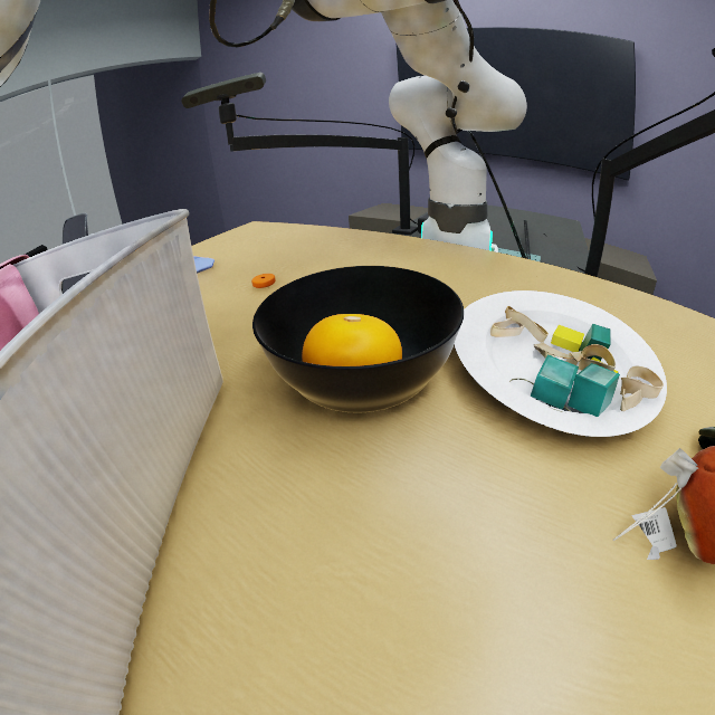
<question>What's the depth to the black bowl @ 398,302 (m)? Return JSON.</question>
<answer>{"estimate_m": 0.349}</answer>
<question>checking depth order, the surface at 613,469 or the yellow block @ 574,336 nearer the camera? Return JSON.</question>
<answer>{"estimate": "surface at 613,469"}</answer>
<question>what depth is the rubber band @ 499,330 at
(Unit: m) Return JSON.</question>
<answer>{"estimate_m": 0.326}</answer>
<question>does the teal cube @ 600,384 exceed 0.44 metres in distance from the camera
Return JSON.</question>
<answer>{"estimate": false}</answer>
